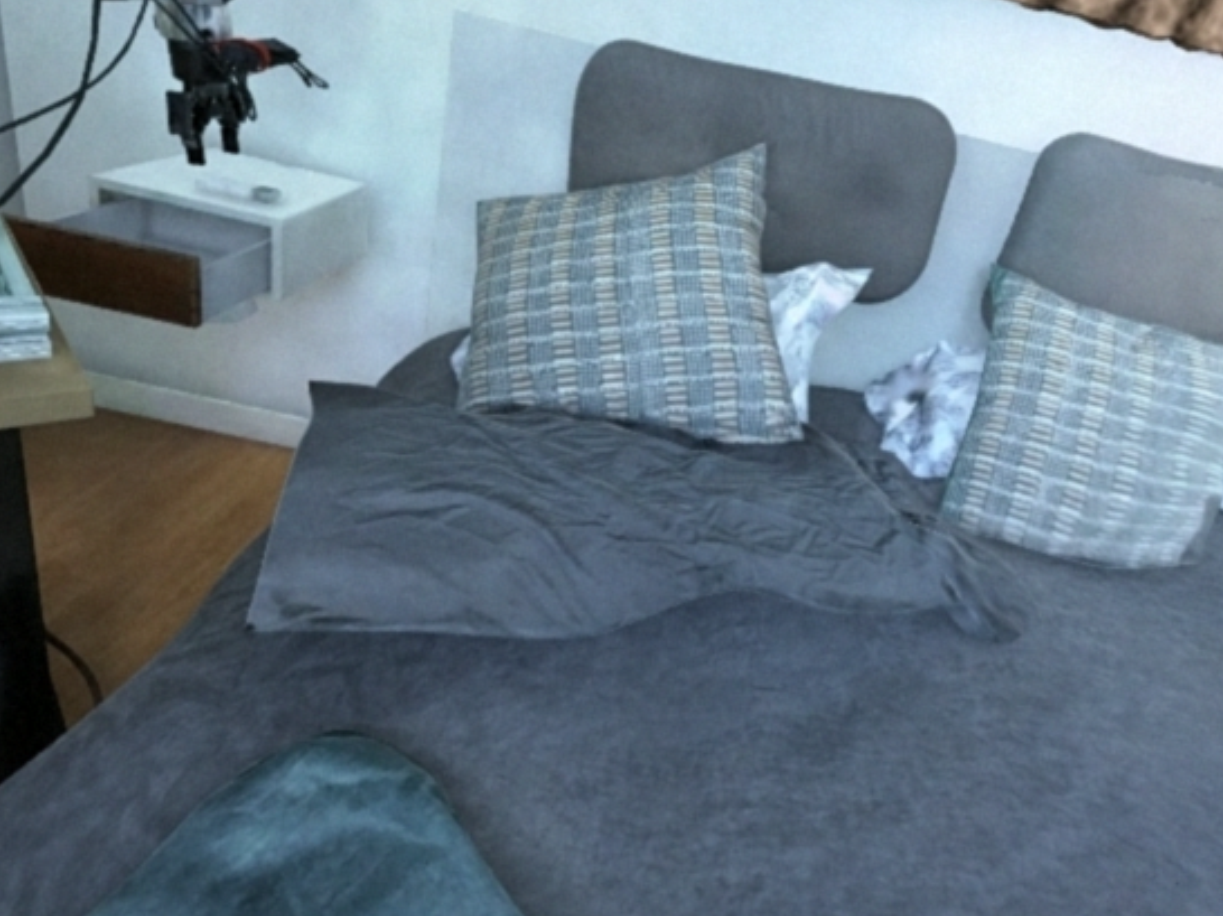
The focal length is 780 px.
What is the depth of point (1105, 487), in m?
1.144
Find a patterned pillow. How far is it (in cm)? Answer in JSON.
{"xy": [1107, 433], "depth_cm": 116.5}
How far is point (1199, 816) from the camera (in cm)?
73.3
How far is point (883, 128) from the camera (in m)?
1.261
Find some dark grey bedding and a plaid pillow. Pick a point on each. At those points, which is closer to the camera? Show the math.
Dark grey bedding: pixel (440, 516), depth ~ 73.4 cm
Plaid pillow: pixel (583, 267), depth ~ 109.1 cm
Compare the depths: 73.4 < 109.1
Answer: dark grey bedding
